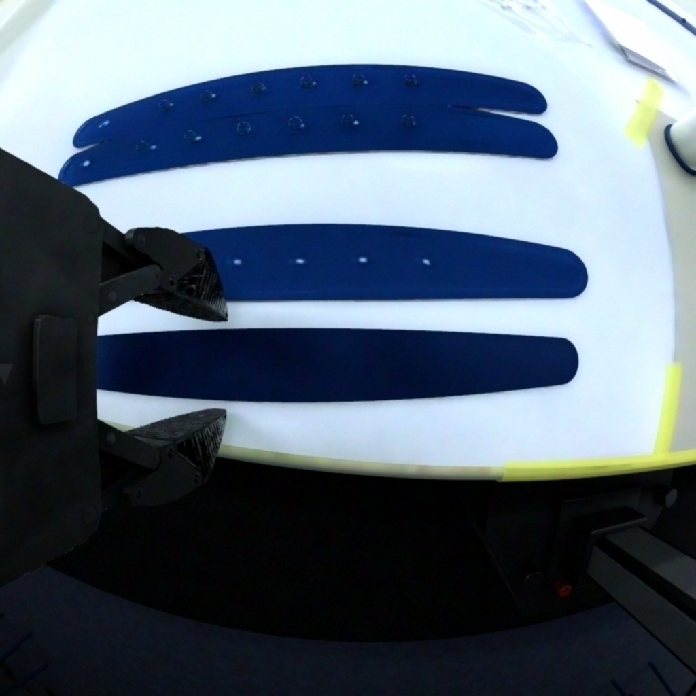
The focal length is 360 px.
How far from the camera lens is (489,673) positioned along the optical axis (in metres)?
0.895

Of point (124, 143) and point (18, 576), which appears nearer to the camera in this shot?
point (18, 576)

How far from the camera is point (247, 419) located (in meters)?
0.199

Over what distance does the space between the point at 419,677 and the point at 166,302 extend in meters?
1.502

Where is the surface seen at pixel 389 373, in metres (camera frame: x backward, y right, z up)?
(-0.195, 0.023, -0.014)

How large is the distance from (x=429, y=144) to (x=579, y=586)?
0.835m

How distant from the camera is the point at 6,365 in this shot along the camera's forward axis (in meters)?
0.043

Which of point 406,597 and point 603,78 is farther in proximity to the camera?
point 406,597

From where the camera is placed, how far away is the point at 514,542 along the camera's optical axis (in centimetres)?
63.8

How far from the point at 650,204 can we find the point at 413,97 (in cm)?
20.6

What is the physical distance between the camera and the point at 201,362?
198mm

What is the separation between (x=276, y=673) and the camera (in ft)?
3.009

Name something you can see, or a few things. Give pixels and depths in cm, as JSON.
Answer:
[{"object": "blue strap", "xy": [465, 361], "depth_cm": 19.4}]

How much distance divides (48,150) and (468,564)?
1282mm

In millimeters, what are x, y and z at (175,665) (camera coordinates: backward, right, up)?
(-924, -711, -1305)

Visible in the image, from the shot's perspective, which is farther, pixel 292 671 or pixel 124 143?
pixel 292 671

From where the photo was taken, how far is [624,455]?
191mm

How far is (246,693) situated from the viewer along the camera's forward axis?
91.3 centimetres
